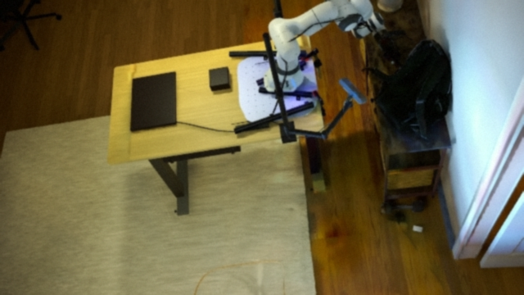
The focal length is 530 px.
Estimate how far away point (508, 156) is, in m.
2.08
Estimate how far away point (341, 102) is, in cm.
395.2
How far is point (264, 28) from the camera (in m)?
4.44
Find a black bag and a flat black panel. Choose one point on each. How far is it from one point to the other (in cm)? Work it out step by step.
Black bag: at (414, 96), depth ≈ 285.6 cm
Flat black panel: at (150, 106), depth ≈ 305.8 cm
Difference in the image plane ≈ 147.6 cm
Depth difference = 305.8 - 285.6 = 20.2 cm
Distance = √(difference in the image plane² + depth difference²) = √(147.6² + 20.2²) = 149.0 cm
